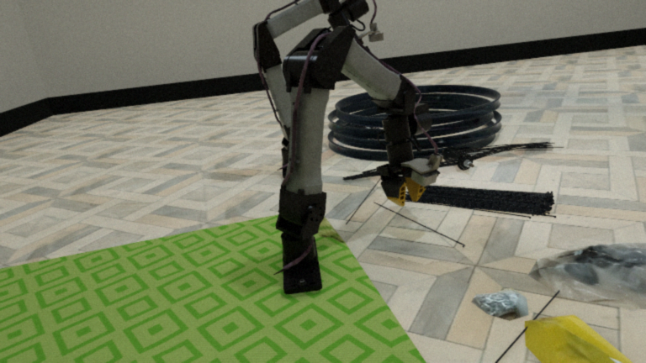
1. Quick one: depth of pixel (x=339, y=128)?
a) 237 cm
b) 166 cm
b)
2. Where along the depth axis is pixel (x=352, y=355), counting from the camera?
a) 66 cm
b) 16 cm
c) 33 cm
d) 8 cm
a)
3. Is pixel (x=205, y=282) nearer the camera than pixel (x=57, y=258), or is it the reverse?
a) pixel (x=57, y=258)
b) pixel (x=205, y=282)
b)
4. Distance to pixel (x=166, y=282) exceeds distance to pixel (x=586, y=355) by how much?
a) 18 cm
b) 30 cm
b)
